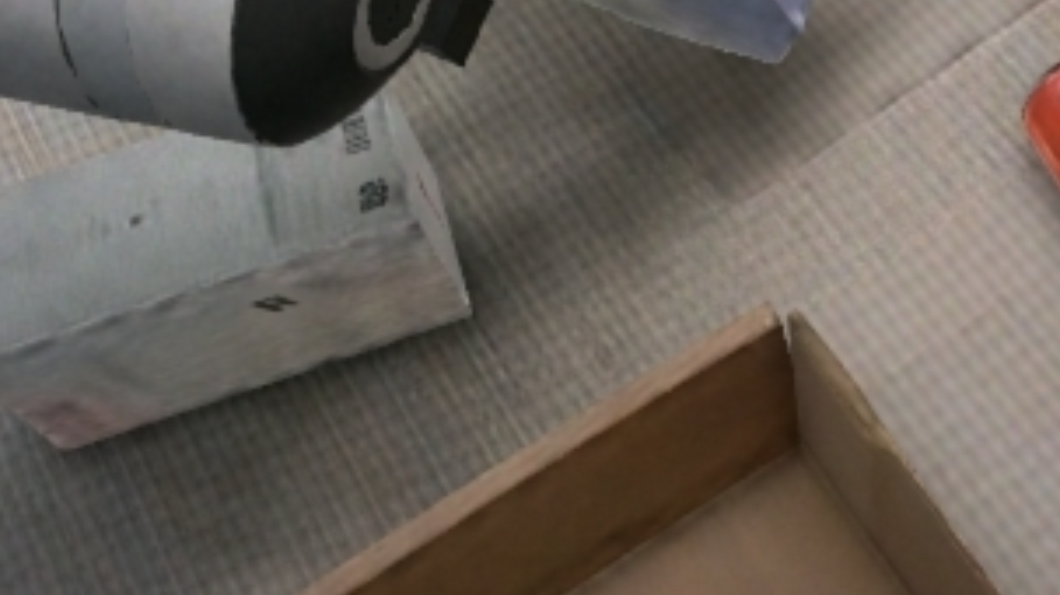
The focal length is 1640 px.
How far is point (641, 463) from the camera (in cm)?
65.2
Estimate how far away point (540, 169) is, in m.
0.818
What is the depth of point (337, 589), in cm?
59.7
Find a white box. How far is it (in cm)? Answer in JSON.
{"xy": [40, 285], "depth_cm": 70.5}
